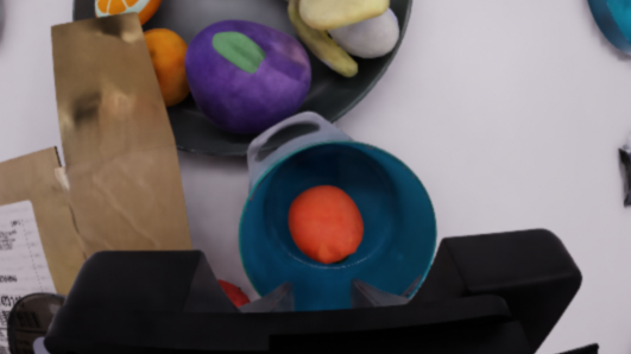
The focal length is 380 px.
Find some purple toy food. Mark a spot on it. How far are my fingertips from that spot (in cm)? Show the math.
Where the fingertips would meet: pixel (321, 287), depth: about 16.1 cm
Purple toy food: pixel (228, 68), depth: about 20.1 cm
Ahead = object depth - fingertip depth = 20.1 - 16.1 = 4.0 cm
Right of the fingertips: about -5.1 cm
Down from the fingertips: about -11.0 cm
Distance = sqrt(ahead^2 + right^2 + down^2) = sqrt(4.0^2 + (-5.1)^2 + (-11.0)^2) = 12.8 cm
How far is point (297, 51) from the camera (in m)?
0.214
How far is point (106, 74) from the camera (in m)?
0.181
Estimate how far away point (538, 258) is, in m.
0.046
